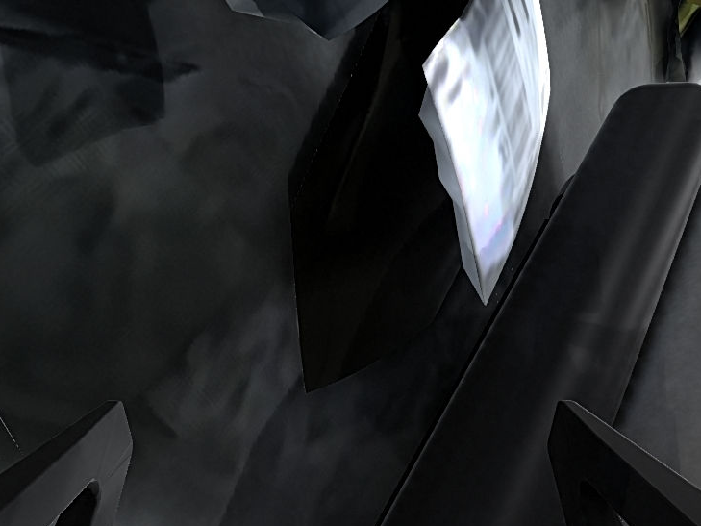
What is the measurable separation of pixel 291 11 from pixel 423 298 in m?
0.16

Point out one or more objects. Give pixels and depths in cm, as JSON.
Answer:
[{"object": "small white envelope parcel", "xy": [487, 183], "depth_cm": 22.6}]

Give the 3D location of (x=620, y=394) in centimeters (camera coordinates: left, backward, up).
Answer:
(-12.4, -24.7, -6.0)

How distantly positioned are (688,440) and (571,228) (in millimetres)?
125

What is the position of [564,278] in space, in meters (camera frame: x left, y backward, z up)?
(-0.111, -0.274, -0.007)

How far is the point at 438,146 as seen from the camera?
0.21 meters

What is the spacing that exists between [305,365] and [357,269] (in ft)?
0.15

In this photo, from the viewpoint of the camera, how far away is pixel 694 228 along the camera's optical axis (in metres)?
0.29

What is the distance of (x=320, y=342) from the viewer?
0.721 ft

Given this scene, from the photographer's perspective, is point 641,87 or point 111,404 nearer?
point 111,404

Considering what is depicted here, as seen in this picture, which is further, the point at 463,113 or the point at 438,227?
the point at 438,227

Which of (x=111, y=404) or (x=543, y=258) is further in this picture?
(x=543, y=258)

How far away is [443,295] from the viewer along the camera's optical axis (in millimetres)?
286

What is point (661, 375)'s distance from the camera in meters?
0.23

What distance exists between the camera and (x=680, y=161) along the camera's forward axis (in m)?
0.31

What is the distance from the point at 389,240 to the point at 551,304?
3.75 inches

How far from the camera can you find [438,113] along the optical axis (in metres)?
0.19

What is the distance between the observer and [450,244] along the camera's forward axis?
269mm
